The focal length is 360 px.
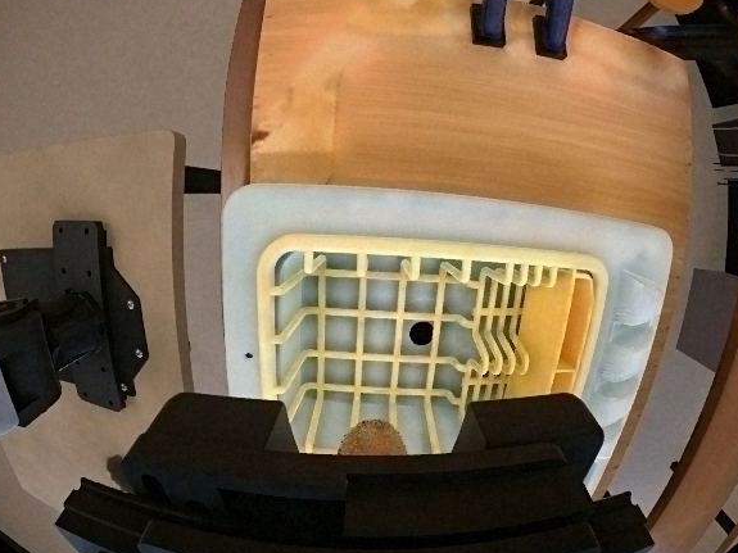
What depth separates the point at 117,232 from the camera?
0.278m

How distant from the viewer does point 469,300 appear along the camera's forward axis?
23.3 centimetres

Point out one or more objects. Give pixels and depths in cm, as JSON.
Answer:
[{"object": "yellow dish rack", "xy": [557, 322], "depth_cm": 17.7}]

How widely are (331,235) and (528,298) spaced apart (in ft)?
0.408

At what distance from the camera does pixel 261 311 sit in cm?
17.3

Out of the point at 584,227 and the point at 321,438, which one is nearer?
the point at 584,227

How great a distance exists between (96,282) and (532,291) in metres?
0.355

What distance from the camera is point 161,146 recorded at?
26.1cm

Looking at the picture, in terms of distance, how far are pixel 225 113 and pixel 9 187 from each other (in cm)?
31.2

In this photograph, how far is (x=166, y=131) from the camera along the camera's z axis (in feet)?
0.848

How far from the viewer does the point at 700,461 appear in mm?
191

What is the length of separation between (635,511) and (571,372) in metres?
0.169

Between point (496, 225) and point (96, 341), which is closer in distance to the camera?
point (496, 225)

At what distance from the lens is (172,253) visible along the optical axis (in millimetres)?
282

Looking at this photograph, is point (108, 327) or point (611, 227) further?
point (108, 327)

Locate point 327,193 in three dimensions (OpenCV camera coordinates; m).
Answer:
(-0.019, -0.039, 0.168)

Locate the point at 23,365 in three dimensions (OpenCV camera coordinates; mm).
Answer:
(-238, 63, 166)

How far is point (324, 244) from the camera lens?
0.542ft
